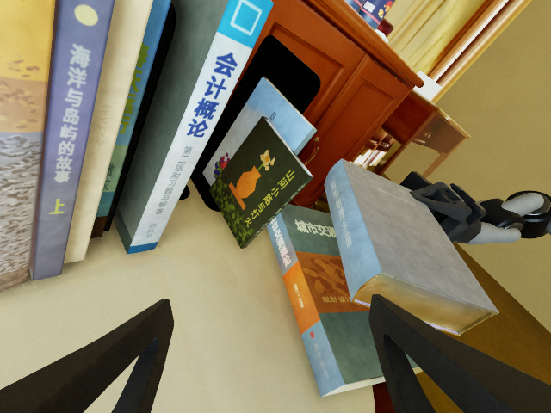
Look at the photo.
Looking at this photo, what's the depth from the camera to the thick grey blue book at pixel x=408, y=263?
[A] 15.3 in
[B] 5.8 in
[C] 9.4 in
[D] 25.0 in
[C]
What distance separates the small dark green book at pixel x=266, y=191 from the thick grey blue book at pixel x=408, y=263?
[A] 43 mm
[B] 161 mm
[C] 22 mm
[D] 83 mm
[B]
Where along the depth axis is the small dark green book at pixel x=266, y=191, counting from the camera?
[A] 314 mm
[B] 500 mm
[A]
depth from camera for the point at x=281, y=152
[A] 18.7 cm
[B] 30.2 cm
[B]
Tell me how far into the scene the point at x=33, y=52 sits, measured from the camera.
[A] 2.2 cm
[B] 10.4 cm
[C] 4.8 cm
[B]
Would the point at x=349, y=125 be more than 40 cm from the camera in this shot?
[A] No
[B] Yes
[B]
